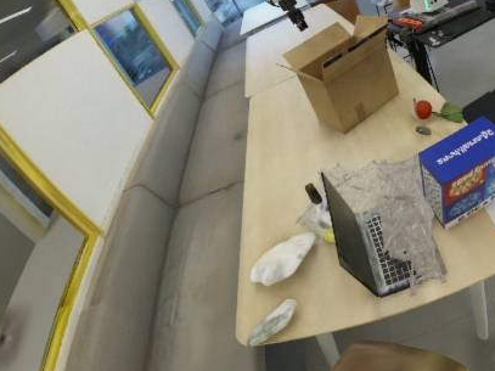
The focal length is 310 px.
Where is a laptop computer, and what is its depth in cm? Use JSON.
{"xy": [366, 237], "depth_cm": 81.5}
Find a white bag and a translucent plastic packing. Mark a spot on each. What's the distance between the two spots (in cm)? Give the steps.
White bag: pixel (286, 254), depth: about 84.3 cm
Translucent plastic packing: pixel (410, 217), depth: about 77.2 cm
Difference in the image plane: about 36.0 cm
Depth difference = 84.3 - 77.2 = 7.1 cm
Distance = sqrt(difference in the image plane^2 + depth difference^2) = sqrt(36.0^2 + 7.1^2) = 36.7 cm
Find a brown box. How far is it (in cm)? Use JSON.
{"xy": [349, 77], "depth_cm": 111.9}
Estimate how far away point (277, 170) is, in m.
1.263
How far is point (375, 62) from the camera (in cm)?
113.4
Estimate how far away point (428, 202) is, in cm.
77.3
